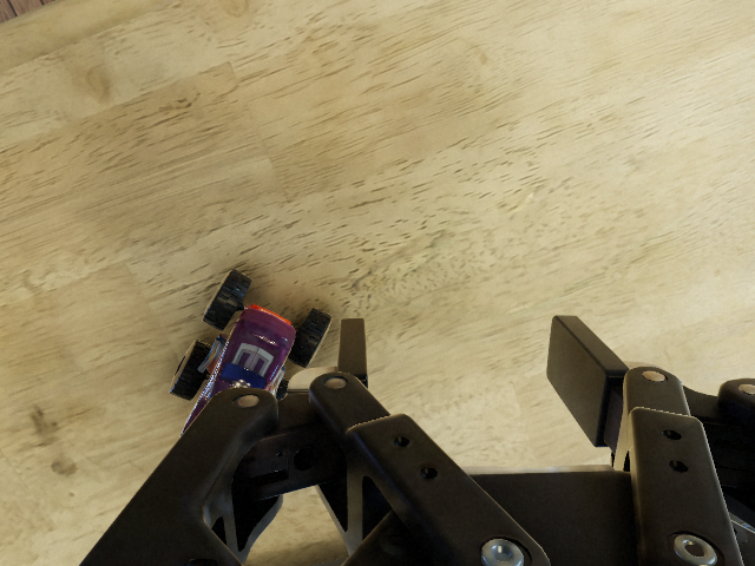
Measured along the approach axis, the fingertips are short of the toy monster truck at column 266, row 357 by fifty-three millimetres.
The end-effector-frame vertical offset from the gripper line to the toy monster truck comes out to thirty-two millimetres down.
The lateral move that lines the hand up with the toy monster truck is sixty-eight millimetres left.
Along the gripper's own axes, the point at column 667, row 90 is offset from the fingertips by one hundred six millimetres right, seventy-three millimetres up and ninety-three millimetres forward.
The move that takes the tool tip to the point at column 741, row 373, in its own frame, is one hundred seventy-three millimetres right, sixty-eight millimetres down and ninety-five millimetres forward.
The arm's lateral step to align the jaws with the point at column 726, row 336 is one hundred fifty-nine millimetres right.
